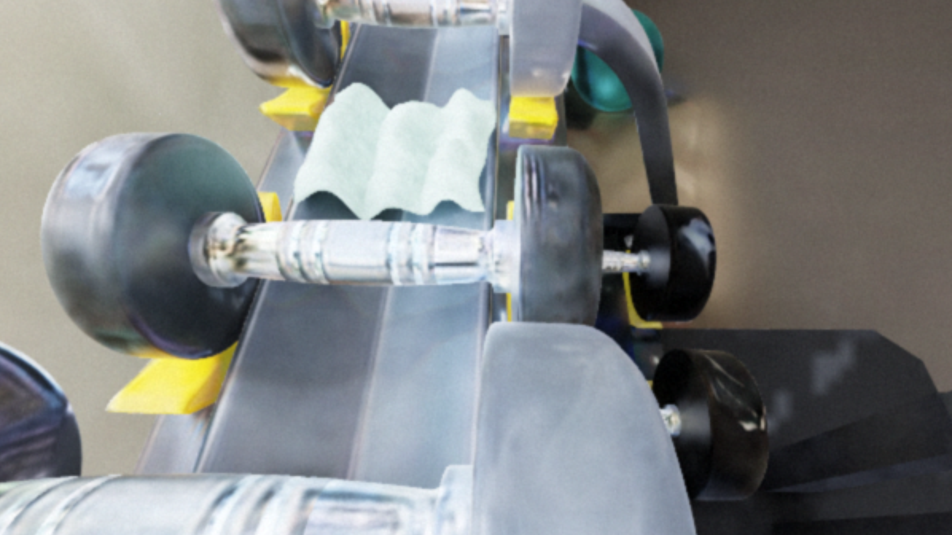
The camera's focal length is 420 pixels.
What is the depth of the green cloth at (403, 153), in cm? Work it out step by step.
Real size ≈ 11.1 cm
Edges: (310, 148), (485, 158)
Size in the image = √((485 − 310)² + (158 − 148)²) = 175 px
Distance from the camera = focal length × real size ÷ size in the image = 420 × 11.1 ÷ 175 = 26.6 cm
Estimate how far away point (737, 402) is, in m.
0.442
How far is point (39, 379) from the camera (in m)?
0.143
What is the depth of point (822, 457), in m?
0.531
